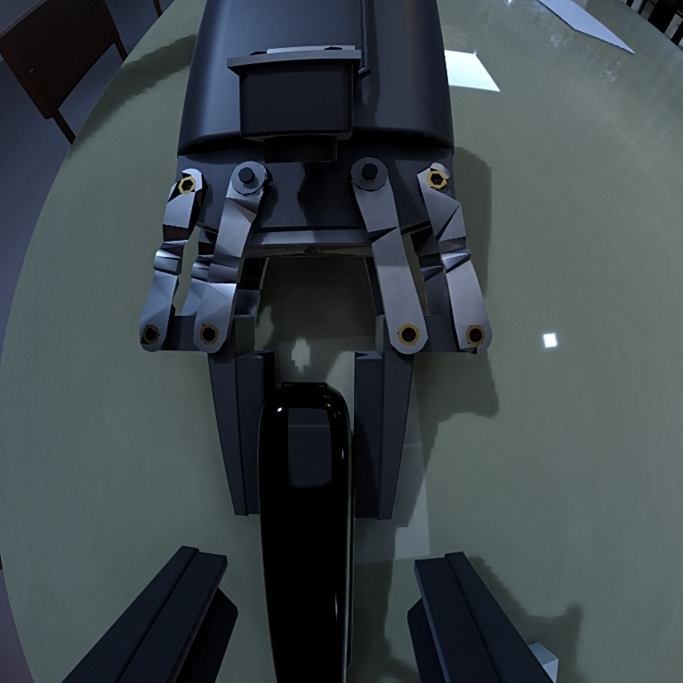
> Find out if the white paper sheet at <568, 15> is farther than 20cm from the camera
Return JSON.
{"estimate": true}
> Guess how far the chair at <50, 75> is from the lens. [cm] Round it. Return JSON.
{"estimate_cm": 44}
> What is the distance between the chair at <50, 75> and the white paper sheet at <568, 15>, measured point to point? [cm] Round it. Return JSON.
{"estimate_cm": 104}
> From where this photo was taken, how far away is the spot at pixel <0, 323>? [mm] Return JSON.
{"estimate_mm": 960}
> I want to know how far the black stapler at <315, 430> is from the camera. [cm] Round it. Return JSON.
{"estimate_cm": 9}
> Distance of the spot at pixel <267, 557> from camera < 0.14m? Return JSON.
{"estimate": true}
